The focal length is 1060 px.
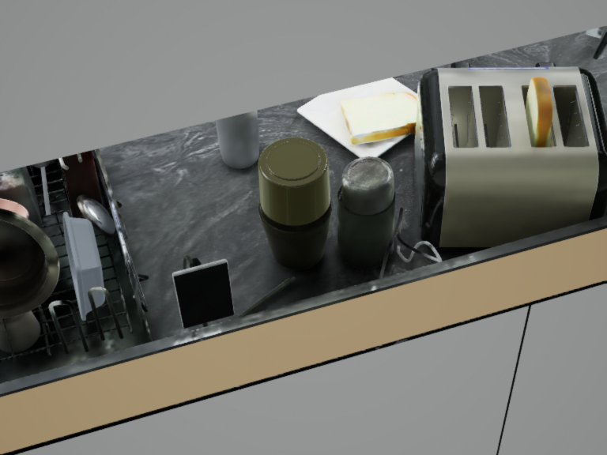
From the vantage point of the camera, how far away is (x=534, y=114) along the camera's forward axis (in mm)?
1578

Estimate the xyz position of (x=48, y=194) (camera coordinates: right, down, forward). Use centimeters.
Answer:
(-42.4, -5.5, 175.5)

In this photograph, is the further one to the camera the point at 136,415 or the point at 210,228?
the point at 210,228

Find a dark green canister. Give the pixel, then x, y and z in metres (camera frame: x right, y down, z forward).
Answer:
(366, 248), at (0.096, 0.032, 1.615)

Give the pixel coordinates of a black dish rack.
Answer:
(99, 289)

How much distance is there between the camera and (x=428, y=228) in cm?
163.7

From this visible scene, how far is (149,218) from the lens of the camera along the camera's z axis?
1.740 m

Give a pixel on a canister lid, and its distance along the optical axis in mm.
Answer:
[371, 196], 1530 mm

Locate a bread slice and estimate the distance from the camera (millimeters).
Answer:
(394, 111), 1839 millimeters

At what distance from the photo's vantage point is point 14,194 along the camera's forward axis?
5.241ft

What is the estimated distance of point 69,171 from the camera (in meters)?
1.551

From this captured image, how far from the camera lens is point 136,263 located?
1.679m

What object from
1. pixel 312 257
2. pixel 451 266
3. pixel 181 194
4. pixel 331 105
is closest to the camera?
pixel 451 266

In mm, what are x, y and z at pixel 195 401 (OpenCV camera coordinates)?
(-160, 259, 1565)

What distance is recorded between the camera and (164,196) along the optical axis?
1.771 m

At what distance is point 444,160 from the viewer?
1550 mm

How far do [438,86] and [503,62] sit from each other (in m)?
0.363

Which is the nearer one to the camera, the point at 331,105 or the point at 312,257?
the point at 312,257

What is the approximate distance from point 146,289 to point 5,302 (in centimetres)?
24.6

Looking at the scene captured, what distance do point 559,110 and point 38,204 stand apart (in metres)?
0.862

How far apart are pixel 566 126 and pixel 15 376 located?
0.944 m
